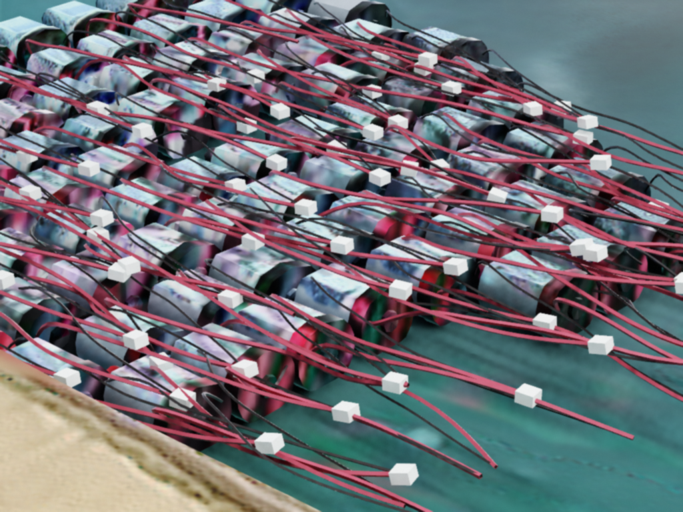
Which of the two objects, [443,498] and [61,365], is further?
[61,365]

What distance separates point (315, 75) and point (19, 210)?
0.109 meters

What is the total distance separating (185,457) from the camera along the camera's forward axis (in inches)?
13.95

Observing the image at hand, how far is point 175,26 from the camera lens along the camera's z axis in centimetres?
59.4

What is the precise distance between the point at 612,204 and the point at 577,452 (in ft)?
0.307

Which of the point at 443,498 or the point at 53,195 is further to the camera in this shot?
the point at 53,195

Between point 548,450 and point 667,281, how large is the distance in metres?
0.043

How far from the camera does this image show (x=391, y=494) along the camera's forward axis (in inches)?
13.75

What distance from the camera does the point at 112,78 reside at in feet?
1.841

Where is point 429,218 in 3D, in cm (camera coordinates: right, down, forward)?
(2.0, -0.9, 46.6)

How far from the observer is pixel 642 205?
451 millimetres

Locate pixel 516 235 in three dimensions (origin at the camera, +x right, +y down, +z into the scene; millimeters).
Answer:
(38, -5, 432)

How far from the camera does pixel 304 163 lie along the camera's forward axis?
1.630ft

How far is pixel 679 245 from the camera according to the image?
42.4 centimetres

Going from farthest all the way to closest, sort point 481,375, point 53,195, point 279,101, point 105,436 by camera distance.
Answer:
point 279,101 → point 53,195 → point 481,375 → point 105,436

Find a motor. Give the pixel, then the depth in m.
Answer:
(27, 44), 0.583 m

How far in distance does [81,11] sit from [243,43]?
6.1 centimetres

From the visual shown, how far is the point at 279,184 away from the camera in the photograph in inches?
19.04
